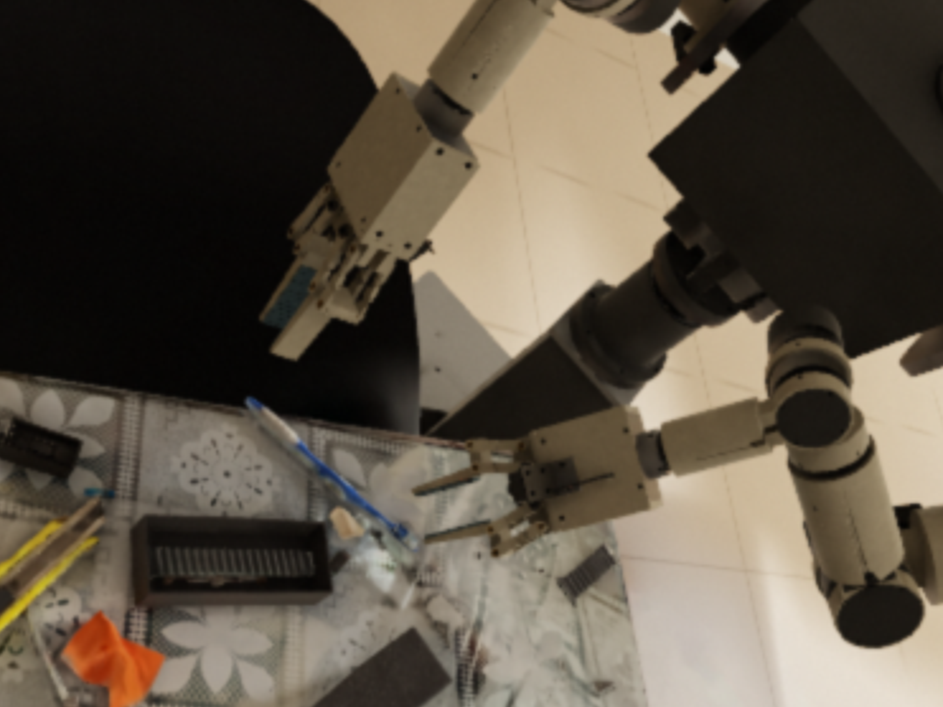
The black box at (263, 532) is approximately 6.9 centimeters in width.
The longest visible dimension of the black box at (263, 532) is 15.3 centimeters.
